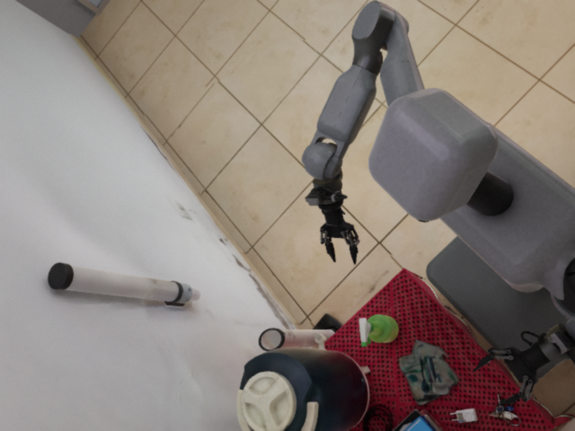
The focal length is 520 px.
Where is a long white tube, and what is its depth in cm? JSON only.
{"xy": [92, 276], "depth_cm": 145.1}
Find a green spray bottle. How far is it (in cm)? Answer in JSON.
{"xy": [388, 324], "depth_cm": 153.3}
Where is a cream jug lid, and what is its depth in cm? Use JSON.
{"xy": [270, 394], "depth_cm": 124.7}
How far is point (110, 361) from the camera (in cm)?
133.7
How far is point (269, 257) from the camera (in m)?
2.734
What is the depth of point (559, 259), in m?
0.894
